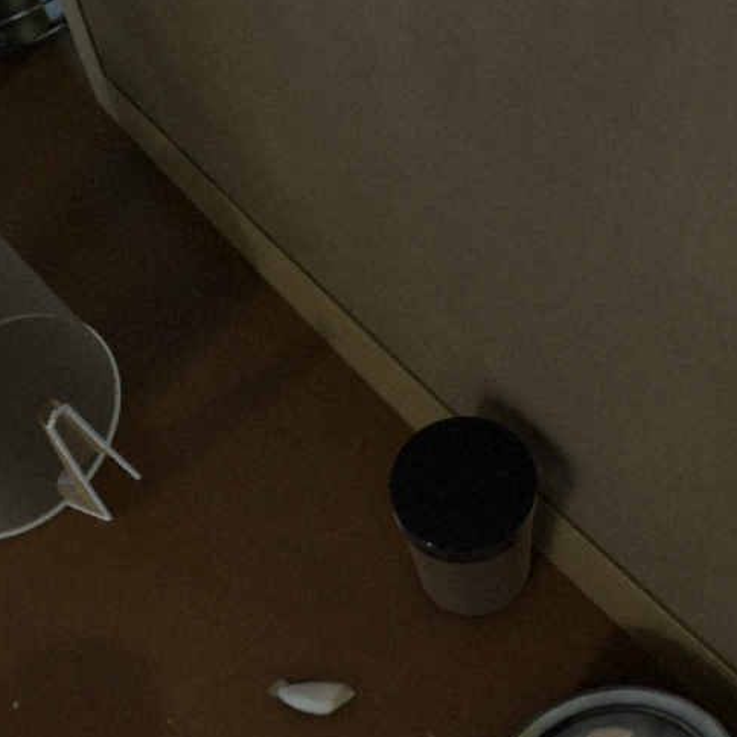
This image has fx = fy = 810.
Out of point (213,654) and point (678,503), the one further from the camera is point (213,654).
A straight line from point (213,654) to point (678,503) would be 19.2 cm long.
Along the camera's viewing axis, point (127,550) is 33.5 cm out.
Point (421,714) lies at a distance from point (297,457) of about 12.2 cm.
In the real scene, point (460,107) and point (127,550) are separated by 24.6 cm, point to point.
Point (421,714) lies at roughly 28.3 cm from the camera.
